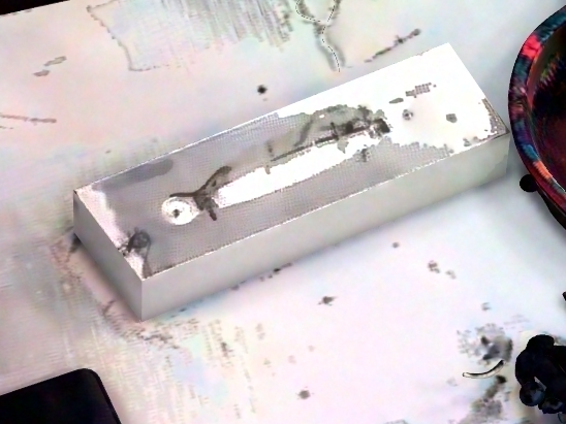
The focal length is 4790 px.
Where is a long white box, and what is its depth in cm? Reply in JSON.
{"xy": [238, 225], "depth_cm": 285.0}
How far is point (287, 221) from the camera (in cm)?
285.1
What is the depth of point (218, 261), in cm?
285.2
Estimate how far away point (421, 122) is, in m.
2.89
